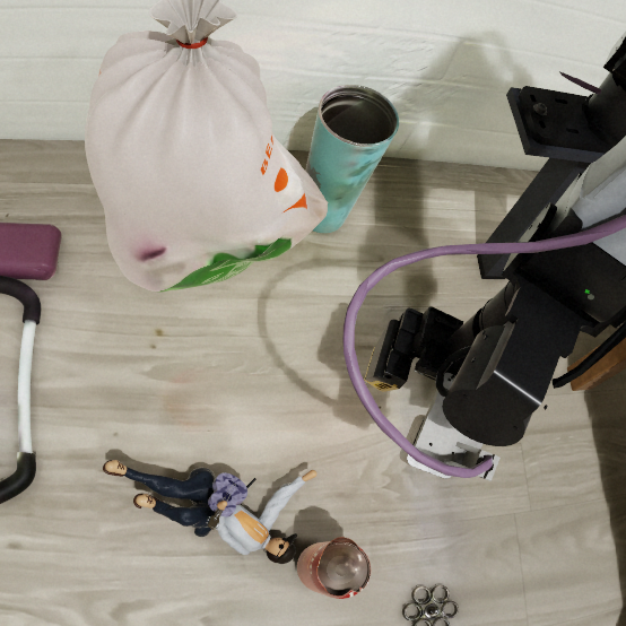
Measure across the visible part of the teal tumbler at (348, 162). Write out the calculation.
Actual span ≈ 8.0 cm
Edge pixels: (311, 141), (370, 175)
Span in pixels = √((370 − 311)² + (175 − 141)²) = 68 px
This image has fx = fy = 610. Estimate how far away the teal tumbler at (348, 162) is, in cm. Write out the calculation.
Distance = focal length × actual span / span in pixels = 610 × 8.0 / 68 = 71.8 cm
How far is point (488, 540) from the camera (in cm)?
66.0
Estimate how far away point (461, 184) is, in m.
0.92
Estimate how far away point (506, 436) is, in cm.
36.7
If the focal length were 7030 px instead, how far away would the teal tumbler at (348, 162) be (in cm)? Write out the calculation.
Distance = focal length × actual span / span in pixels = 7030 × 8.0 / 68 = 827.1 cm
